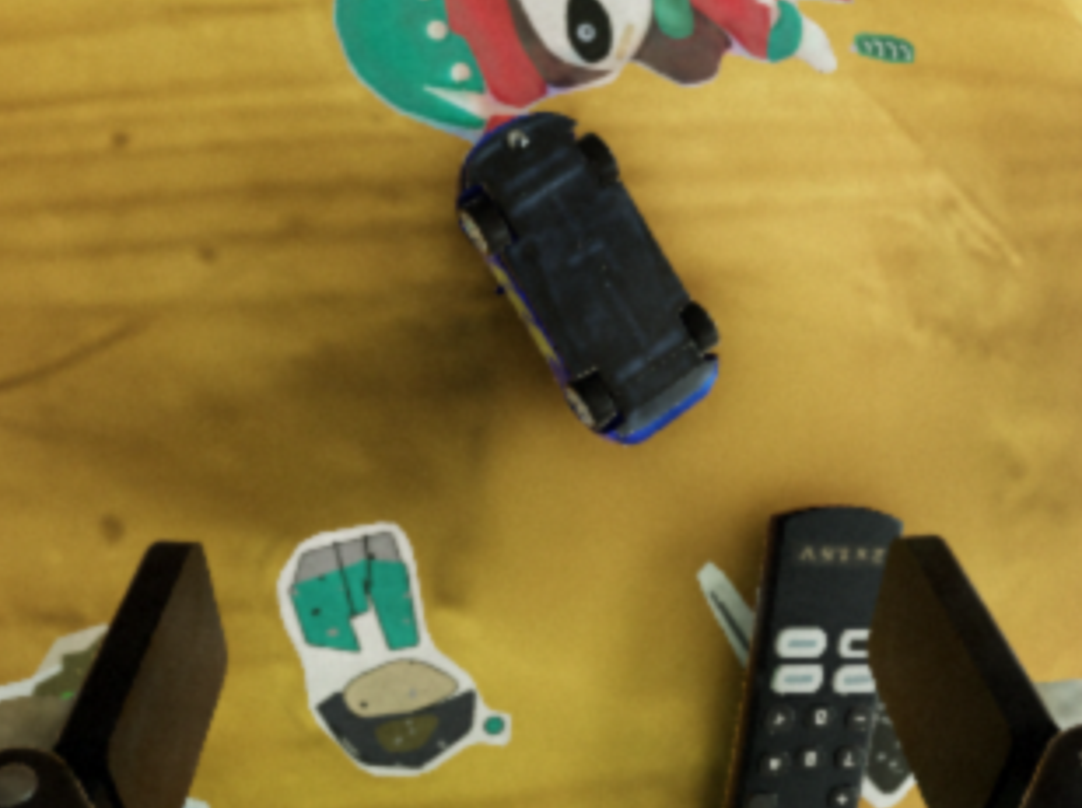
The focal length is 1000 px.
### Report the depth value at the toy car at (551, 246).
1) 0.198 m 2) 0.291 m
1

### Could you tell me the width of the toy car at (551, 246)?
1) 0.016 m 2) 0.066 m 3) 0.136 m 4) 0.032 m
4

